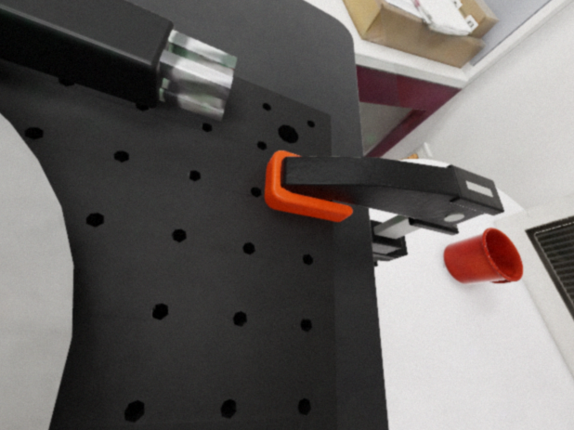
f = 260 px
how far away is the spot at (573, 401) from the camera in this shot 47.5 cm from the camera.
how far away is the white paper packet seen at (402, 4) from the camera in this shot 64.8 cm from the camera.
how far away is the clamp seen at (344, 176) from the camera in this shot 10.6 cm from the camera.
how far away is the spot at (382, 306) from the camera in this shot 38.5 cm from the camera.
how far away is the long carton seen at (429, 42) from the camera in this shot 74.3 cm from the camera.
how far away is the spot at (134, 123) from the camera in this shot 10.2 cm from the camera.
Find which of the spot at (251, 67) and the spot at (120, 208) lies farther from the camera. Looks like the spot at (251, 67).
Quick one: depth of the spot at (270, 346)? About 9.1 cm.
